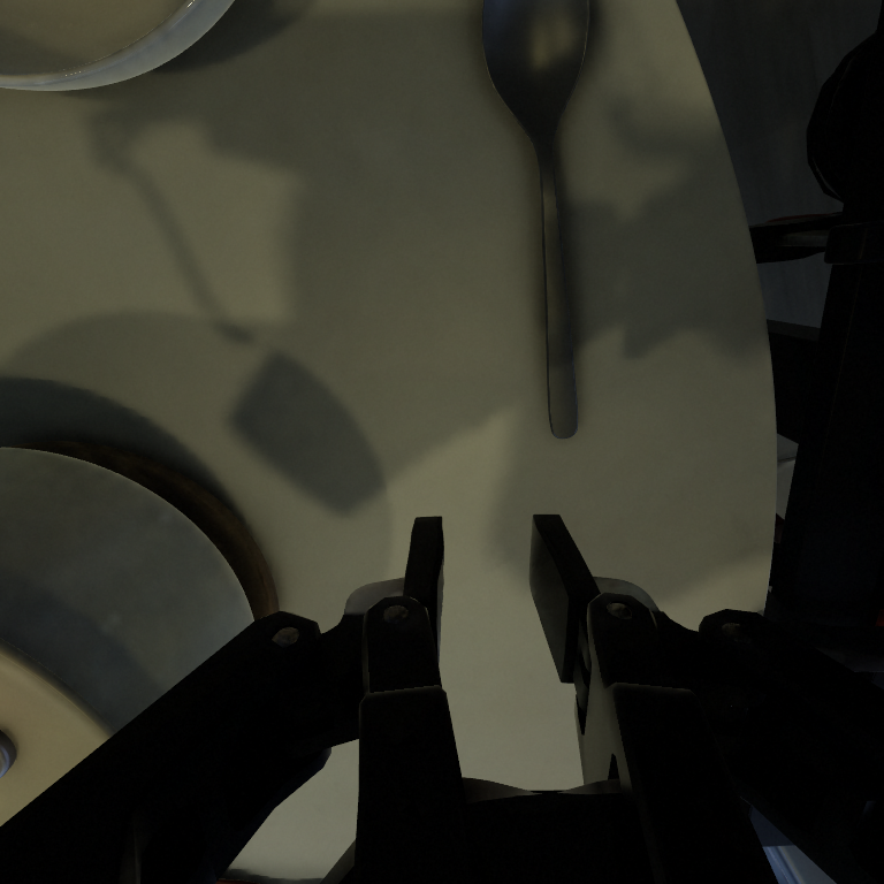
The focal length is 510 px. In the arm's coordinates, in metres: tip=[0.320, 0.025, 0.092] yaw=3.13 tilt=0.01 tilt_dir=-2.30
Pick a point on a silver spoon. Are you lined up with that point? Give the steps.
Silver spoon: pixel (526, 35)
Where the gripper would land: (464, 425)
Offset right in the image ~ 0.020 m
Offset up in the image ~ 0.152 m
Image right, in the arm's axes = (cos(yaw), sin(yaw)) = (cos(3.13), sin(3.13)) = (-1.000, 0.012)
Image up, in the arm's axes = (-sin(yaw), cos(yaw)) = (-0.012, -1.000)
Move = offset right * image right + offset up * image up = 0.020 * (-1.000, 0.012) + 0.152 * (-0.012, -1.000) = (-0.022, -0.152) m
New position = tip + move = (0.320, 0.025) + (-0.022, -0.152) = (0.298, -0.127) m
Distance to move = sqrt((-0.022)**2 + (-0.152)**2) = 0.154 m
Lined up (within 0.02 m)? 0.154 >= 0.02, so no
